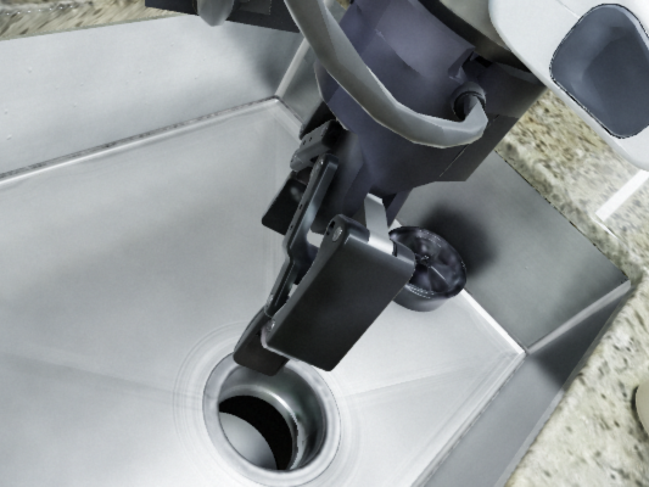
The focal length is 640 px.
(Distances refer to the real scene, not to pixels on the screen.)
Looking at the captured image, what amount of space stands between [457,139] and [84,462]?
0.355 metres

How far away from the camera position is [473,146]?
223 mm

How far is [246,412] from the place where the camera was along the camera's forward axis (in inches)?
23.99

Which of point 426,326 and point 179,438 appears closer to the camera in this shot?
point 179,438

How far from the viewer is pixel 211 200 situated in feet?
1.921

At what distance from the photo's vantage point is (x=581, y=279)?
579mm

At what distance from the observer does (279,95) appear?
0.717 metres

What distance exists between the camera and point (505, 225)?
1.986 ft

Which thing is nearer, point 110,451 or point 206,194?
point 110,451

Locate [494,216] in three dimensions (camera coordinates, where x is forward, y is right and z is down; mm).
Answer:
(609, 160, -26)

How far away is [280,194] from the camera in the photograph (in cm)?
33.2

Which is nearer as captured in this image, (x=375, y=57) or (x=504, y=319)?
(x=375, y=57)

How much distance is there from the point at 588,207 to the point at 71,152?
1.451 feet

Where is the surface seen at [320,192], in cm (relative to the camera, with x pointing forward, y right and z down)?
(24.6, -0.1, -1.9)

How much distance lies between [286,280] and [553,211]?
1.292 feet

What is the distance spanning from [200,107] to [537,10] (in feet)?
1.609

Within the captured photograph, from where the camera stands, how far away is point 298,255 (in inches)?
9.70

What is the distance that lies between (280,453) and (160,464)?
7.81 inches

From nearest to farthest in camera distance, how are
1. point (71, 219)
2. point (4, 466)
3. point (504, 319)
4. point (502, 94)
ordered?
point (502, 94) < point (4, 466) < point (71, 219) < point (504, 319)

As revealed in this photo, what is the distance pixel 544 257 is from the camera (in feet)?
1.944

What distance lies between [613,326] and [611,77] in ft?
1.134

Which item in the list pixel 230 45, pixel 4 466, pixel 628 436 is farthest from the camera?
pixel 230 45

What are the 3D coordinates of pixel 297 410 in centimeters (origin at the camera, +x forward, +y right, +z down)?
(53.7, -2.3, 14.0)
